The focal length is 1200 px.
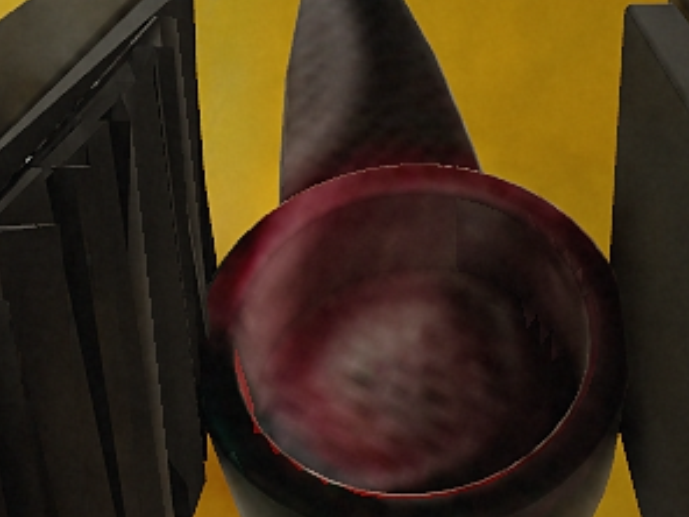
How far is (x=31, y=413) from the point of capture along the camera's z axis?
0.05 metres

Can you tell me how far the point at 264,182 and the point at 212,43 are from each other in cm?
4.3

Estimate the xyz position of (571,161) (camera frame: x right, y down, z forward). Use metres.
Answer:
(0.046, -0.020, 0.242)

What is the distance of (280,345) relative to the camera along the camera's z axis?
89mm

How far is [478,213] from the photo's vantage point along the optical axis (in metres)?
0.09

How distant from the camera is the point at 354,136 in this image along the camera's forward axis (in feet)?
0.32

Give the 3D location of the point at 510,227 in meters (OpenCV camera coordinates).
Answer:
(0.012, -0.002, 0.084)

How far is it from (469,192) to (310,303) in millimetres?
15

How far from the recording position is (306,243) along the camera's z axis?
85mm

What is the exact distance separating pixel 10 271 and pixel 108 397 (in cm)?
1.2

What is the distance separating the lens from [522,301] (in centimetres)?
8.9

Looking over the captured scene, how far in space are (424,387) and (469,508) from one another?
0.061ft

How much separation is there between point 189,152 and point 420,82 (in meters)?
0.03

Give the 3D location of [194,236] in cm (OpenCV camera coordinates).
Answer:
(-0.9, -0.1, 7.5)

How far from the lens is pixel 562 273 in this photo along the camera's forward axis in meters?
0.08

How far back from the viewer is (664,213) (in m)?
0.06

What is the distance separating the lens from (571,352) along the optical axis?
0.09 m
